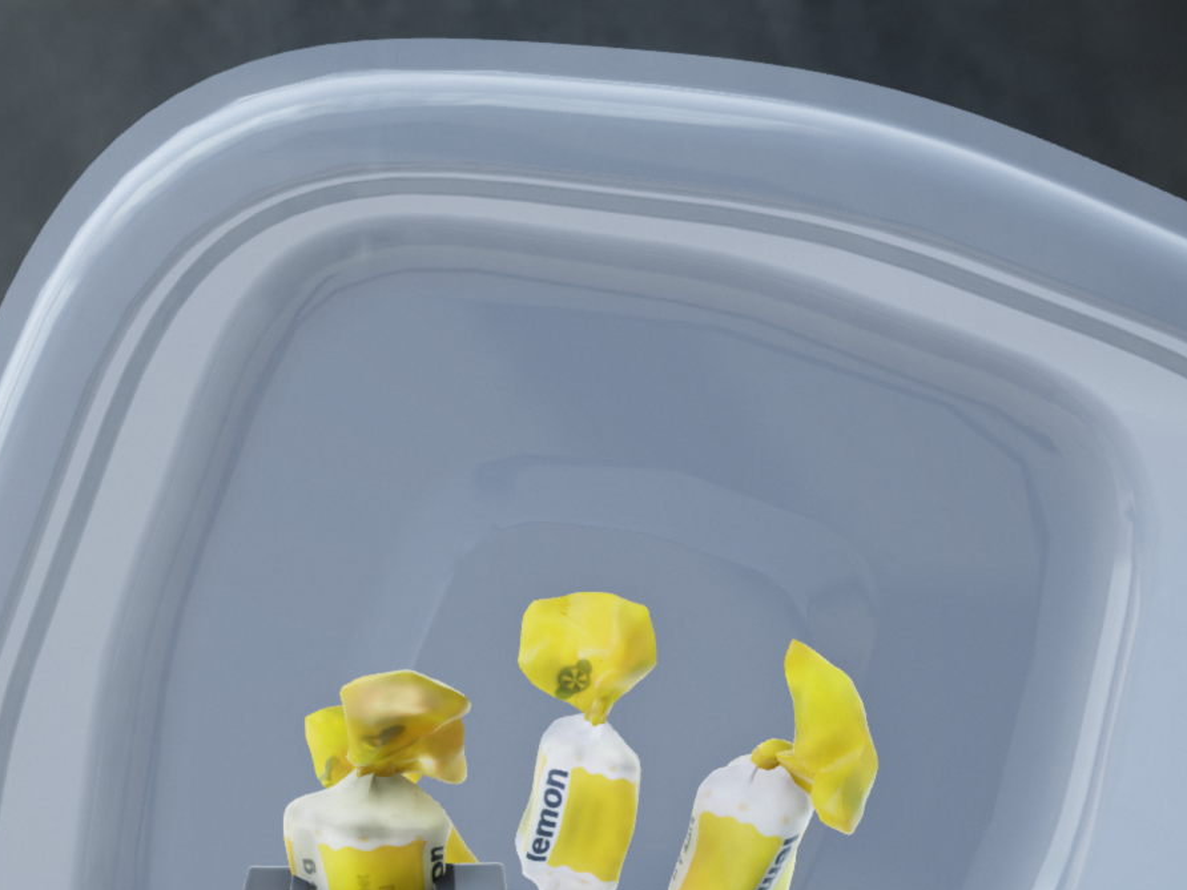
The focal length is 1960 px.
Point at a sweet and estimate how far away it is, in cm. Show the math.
Position in the image: (342, 834)
Endpoints: (287, 856), (444, 874)
Size in the image = √((444 - 287)² + (874 - 856)²) = 158 px
True size ≈ 1.6 cm
Distance = focal length · true size / size in the image = 1960 · 1.6 / 158 = 19.8 cm
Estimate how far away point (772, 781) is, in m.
0.25
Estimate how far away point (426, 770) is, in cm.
19.3
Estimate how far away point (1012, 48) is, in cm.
24.7
